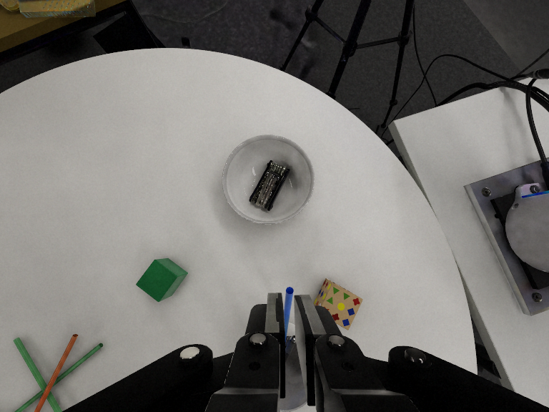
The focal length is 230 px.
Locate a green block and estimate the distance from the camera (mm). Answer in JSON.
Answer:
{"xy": [171, 274], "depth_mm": 374}

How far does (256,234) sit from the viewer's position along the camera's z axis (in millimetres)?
434

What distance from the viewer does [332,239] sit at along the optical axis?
1.417 feet

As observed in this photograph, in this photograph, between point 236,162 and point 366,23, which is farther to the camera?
point 366,23

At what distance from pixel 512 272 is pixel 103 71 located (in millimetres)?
914

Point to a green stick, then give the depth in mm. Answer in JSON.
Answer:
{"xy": [31, 365], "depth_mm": 384}

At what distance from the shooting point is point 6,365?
0.395 metres

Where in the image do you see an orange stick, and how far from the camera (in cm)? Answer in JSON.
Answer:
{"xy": [73, 341], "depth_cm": 37.7}

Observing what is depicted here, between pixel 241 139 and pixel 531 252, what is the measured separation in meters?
0.559

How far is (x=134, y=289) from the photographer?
417 millimetres

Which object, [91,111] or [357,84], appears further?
[357,84]

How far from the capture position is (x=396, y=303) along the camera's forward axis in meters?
0.412

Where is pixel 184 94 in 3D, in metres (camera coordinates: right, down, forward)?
(-0.195, -0.241, 0.487)

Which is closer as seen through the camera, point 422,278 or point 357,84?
point 422,278

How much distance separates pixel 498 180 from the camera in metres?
0.440

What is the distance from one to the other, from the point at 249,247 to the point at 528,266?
503 mm

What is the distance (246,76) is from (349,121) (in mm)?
245

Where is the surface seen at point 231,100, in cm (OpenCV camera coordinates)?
(-9.3, -22.6, 48.4)

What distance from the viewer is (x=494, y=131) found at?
0.472 m

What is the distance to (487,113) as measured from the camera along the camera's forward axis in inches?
18.85
